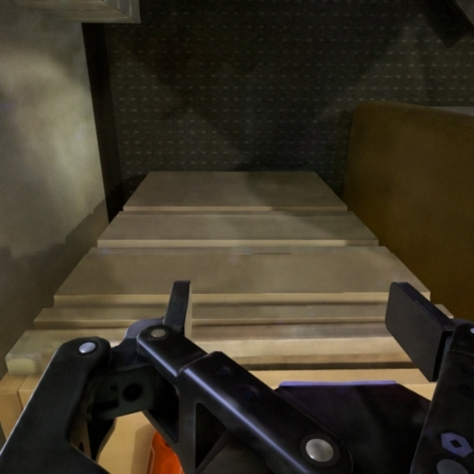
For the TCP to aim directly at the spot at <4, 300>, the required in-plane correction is 29.7 centimeters left and 14.3 centimeters down.
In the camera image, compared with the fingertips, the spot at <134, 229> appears higher.
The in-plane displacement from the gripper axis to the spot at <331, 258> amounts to 10.6 centimeters right and 9.1 centimeters down.
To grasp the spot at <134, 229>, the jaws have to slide left.
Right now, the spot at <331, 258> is 30.3 centimeters from the gripper tips.
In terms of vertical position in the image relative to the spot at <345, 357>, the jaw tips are further up.
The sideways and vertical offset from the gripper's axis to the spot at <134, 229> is 15.1 centimeters left and 8.1 centimeters down.
